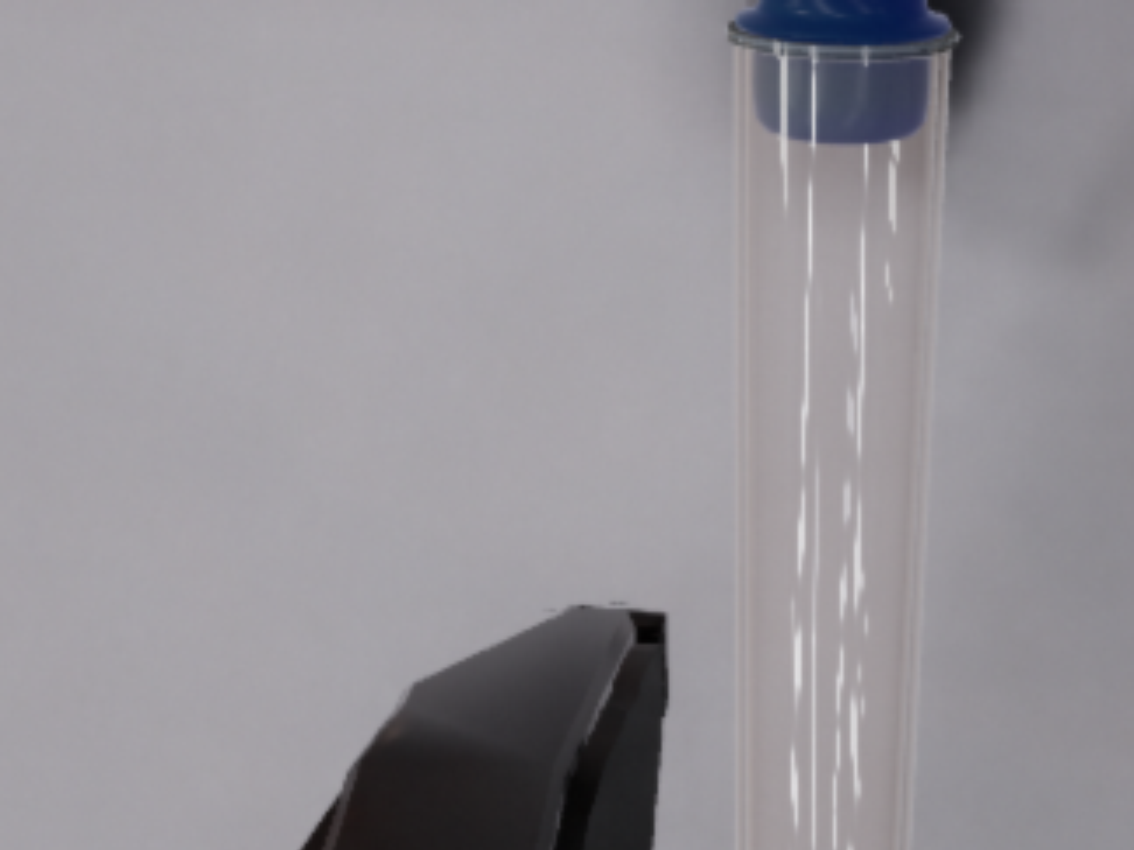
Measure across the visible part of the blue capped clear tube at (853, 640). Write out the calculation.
Real span ≈ 1.2 cm
Endpoints: (735, 640), (920, 640)
Span in pixels = 920 − 735 = 185 px
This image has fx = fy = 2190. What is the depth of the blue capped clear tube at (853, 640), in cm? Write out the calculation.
Depth = focal length × real span ÷ span in pixels = 2190 × 1.2 ÷ 185 = 14.2 cm
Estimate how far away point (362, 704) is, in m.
0.163
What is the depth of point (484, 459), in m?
0.154
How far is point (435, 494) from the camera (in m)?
0.156
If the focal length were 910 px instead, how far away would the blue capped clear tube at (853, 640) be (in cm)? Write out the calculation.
Depth = focal length × real span ÷ span in pixels = 910 × 1.2 ÷ 185 = 5.9 cm
